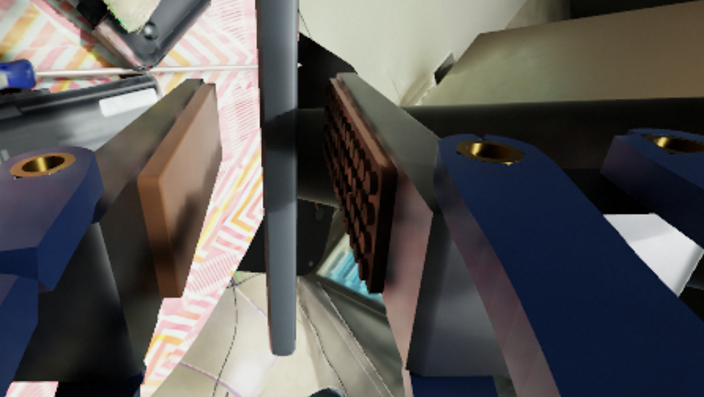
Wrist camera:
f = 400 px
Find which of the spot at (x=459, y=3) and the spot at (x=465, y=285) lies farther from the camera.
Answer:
the spot at (x=459, y=3)
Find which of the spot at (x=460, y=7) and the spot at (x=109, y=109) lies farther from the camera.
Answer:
the spot at (x=460, y=7)
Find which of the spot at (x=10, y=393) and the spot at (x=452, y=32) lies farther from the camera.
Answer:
the spot at (x=452, y=32)
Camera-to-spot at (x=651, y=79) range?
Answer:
around 1.25 metres
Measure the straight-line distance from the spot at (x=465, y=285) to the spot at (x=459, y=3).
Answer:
around 1.87 metres
